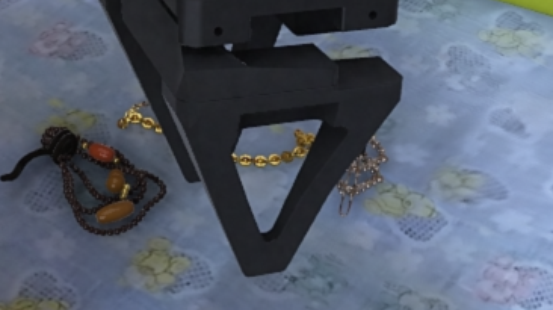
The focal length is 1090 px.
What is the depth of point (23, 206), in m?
0.491
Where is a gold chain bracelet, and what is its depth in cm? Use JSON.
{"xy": [305, 141], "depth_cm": 52.3}
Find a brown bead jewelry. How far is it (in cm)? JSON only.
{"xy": [67, 142], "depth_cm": 50.4}
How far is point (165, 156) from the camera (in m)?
0.516
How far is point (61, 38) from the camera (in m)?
0.564
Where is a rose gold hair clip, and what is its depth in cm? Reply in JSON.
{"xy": [373, 162], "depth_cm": 51.8}
